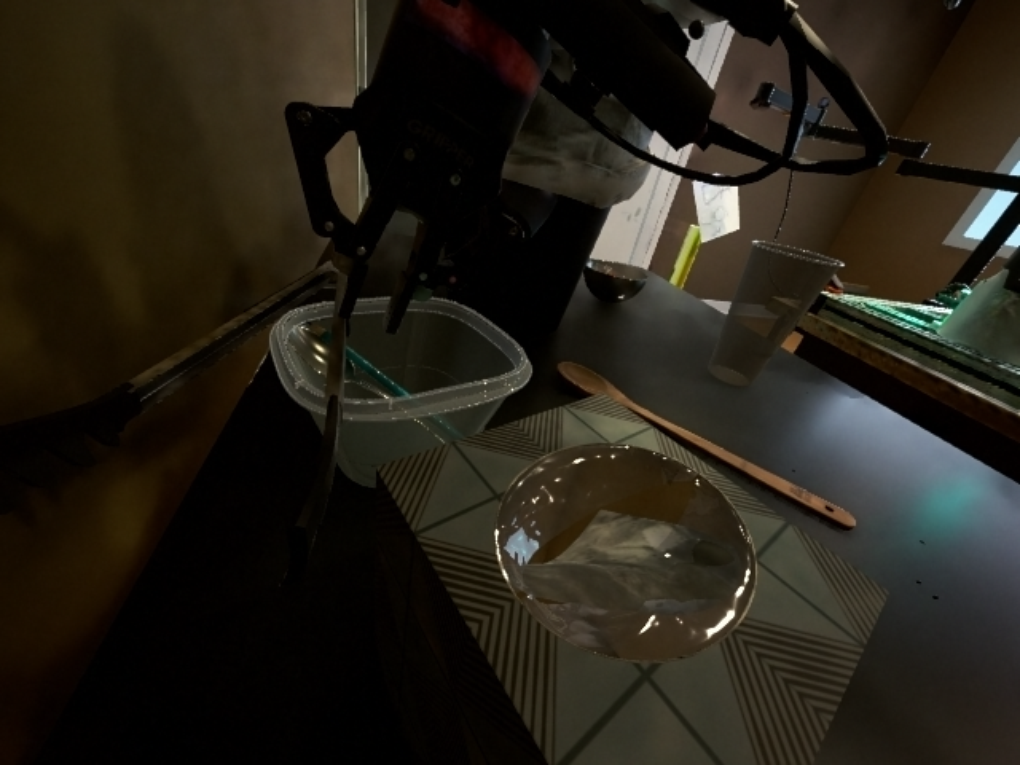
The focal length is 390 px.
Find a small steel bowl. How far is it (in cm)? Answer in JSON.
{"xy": [609, 290], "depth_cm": 69.8}
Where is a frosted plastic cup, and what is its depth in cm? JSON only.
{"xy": [762, 284], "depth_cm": 45.1}
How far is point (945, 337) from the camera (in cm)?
56.9
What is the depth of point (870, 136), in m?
0.137
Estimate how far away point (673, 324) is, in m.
0.706
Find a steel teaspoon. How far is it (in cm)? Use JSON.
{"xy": [313, 351], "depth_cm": 28.6}
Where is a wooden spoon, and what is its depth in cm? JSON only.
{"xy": [819, 507], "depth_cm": 33.0}
